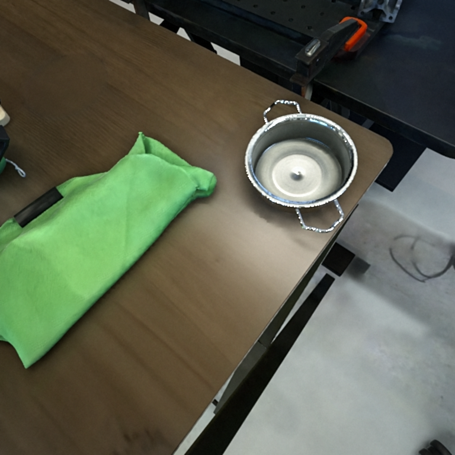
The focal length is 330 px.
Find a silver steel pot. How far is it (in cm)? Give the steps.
Location: (286, 167)
Opposite edges: (251, 139), (345, 190)
Apparent size = sqrt((345 - 251)^2 + (190 - 139)^2) = 107 px
Physical size ≈ 9.7 cm
Depth = focal length * physical size / apparent size = 330 * 9.7 / 107 = 29.9 cm
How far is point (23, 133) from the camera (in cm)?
38.6
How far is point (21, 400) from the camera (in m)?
0.274
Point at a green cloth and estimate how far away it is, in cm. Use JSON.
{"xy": [100, 212], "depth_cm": 31.1}
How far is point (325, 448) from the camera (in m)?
0.821
